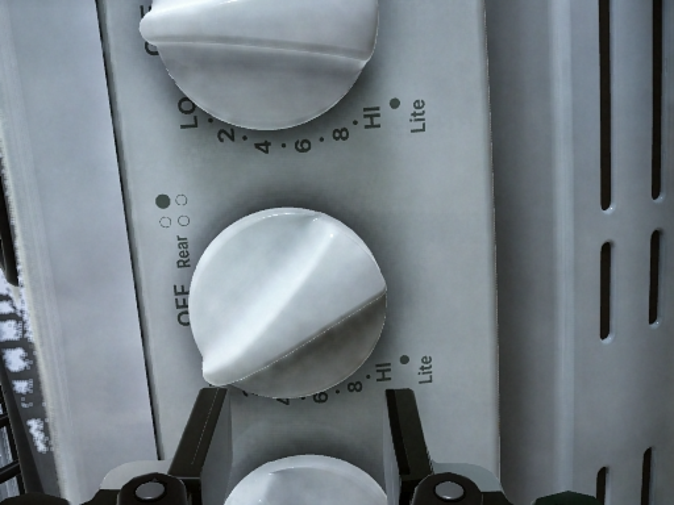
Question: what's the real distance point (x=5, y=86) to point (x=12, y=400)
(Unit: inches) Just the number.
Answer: 10.4

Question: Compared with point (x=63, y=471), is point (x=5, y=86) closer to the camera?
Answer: yep

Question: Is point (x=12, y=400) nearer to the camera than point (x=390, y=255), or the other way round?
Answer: point (x=390, y=255)

